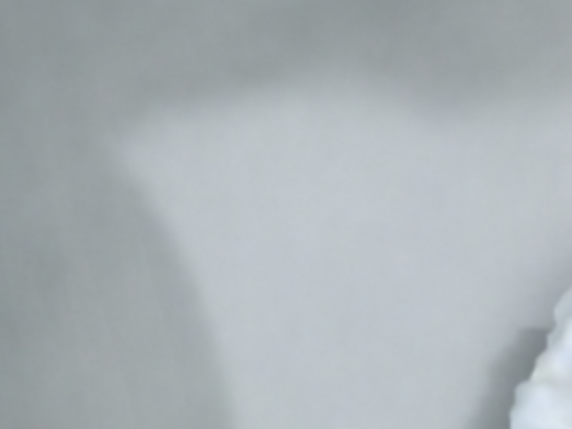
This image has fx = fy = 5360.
sensor-to-point at <224, 386> distance: 62 cm
estimated depth of the point at <235, 9>: 65 cm
measured depth of the point at <496, 397>: 62 cm
distance between the point at <90, 344> and the point at <235, 9>: 5 cm
camera depth of the point at <53, 408>: 62 cm
